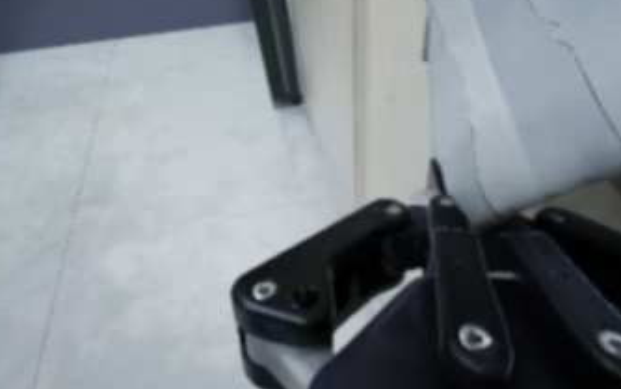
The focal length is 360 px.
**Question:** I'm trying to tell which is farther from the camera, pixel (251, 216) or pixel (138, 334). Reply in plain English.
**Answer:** Pixel (251, 216) is further.

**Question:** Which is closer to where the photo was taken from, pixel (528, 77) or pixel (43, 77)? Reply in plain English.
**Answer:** Pixel (528, 77) is closer.

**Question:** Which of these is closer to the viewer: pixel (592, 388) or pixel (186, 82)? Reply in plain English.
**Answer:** Pretty sure it's pixel (592, 388).

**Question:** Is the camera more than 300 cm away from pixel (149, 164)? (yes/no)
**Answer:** No

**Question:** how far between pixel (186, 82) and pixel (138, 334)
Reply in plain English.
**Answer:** That's roughly 95.1 cm.

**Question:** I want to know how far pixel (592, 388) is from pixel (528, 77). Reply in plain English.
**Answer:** I get 6.8 cm.

